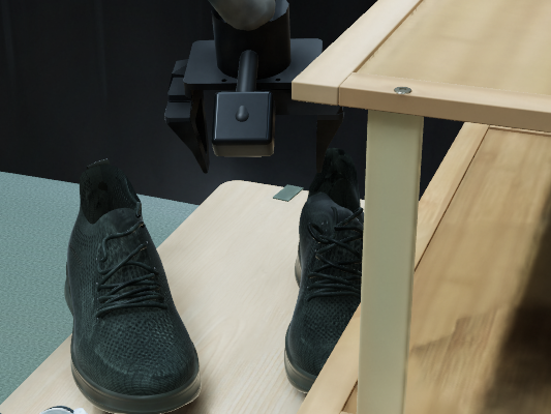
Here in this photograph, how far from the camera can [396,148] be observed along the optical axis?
46.7cm

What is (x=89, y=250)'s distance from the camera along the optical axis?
939mm

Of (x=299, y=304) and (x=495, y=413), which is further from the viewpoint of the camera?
(x=299, y=304)

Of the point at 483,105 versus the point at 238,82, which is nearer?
the point at 483,105

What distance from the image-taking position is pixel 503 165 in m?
0.845

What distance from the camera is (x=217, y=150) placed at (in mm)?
736

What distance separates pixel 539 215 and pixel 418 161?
325 mm

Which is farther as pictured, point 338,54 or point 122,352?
point 122,352

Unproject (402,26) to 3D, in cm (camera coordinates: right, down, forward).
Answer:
(6.5, -9.2, 54.6)

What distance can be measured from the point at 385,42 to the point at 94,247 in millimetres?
479

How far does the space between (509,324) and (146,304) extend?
34.5 cm

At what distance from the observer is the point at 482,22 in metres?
0.552

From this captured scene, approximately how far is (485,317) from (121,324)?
340mm

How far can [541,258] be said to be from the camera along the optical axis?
70.8cm

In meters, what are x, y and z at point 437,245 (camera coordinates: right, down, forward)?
(0.110, 0.026, 0.724)

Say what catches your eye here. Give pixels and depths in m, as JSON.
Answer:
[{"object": "black knit sneaker", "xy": [117, 346], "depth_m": 0.854}]

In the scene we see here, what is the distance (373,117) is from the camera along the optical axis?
46.5cm

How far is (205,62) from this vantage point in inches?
32.03
